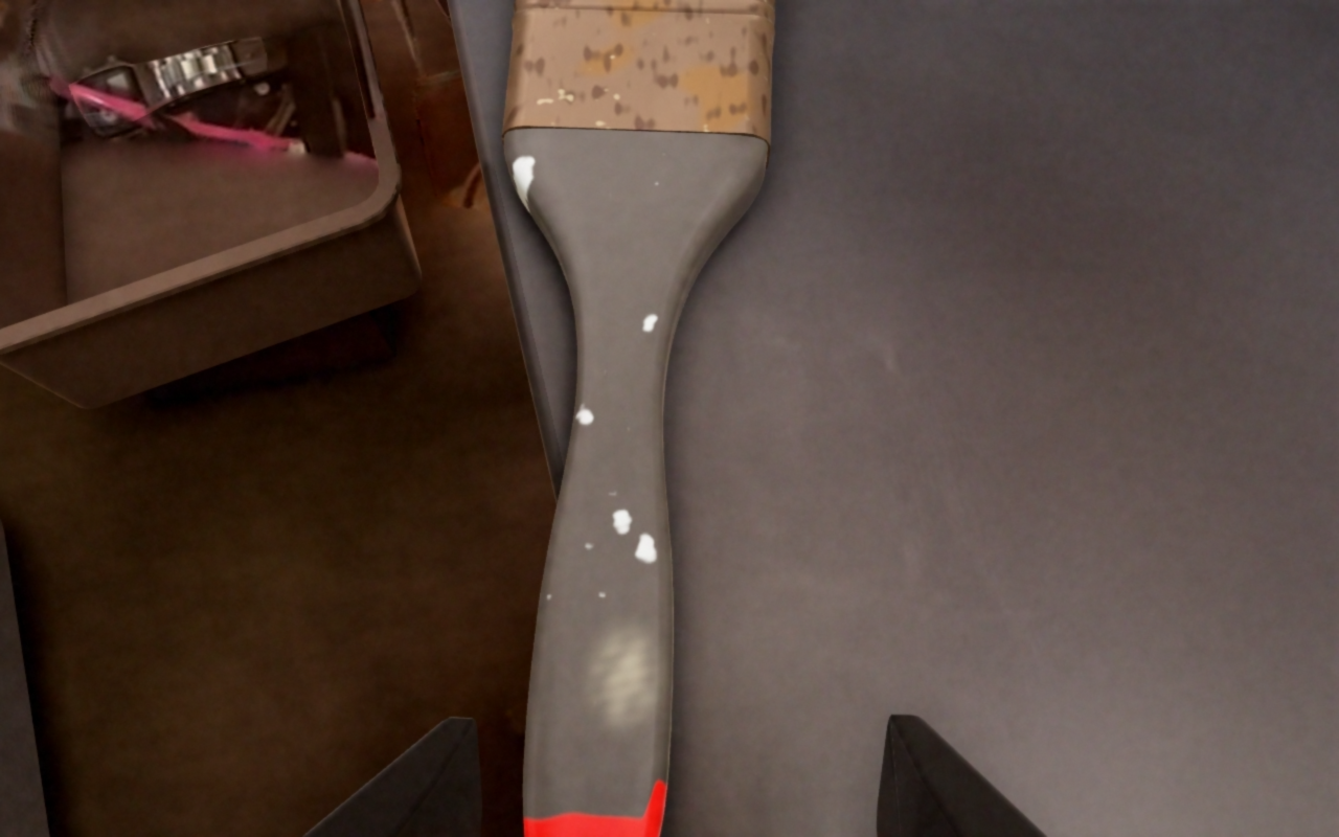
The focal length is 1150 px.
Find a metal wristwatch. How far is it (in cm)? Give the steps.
Pixel: (134, 90)
Edge pixels: (79, 108), (264, 47)
Size in pixels = √((264 − 79)² + (108 − 47)²) = 195 px
True size ≈ 10.2 cm
Depth = focal length × true size / size in pixels = 1150 × 10.2 / 195 = 60.2 cm
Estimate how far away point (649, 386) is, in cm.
15.6
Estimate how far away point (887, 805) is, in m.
0.111
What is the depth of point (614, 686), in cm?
14.2
